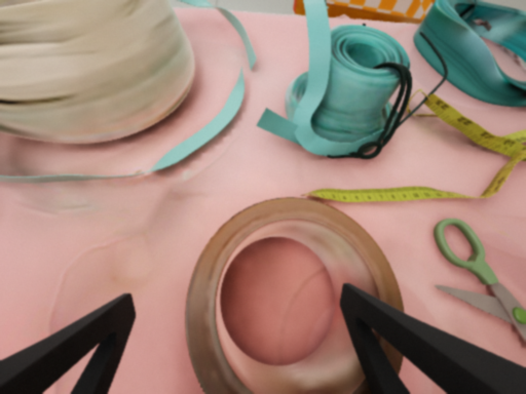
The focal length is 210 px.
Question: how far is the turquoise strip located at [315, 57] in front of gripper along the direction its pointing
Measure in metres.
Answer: 0.097 m

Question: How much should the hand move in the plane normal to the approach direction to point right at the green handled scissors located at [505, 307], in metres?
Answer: Right 0.180 m / down 0.041 m

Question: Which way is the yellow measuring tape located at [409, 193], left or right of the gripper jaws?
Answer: Right

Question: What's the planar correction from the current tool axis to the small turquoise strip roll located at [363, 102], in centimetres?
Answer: Right 9.8 cm / up 9.5 cm

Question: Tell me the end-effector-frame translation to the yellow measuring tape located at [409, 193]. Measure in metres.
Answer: Right 0.143 m / up 0.023 m / forward 0.081 m

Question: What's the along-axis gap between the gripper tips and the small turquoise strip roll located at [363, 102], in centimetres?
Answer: 9.5 cm

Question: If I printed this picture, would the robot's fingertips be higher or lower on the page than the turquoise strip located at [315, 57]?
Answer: Lower

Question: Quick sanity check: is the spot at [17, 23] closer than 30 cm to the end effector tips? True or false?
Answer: True

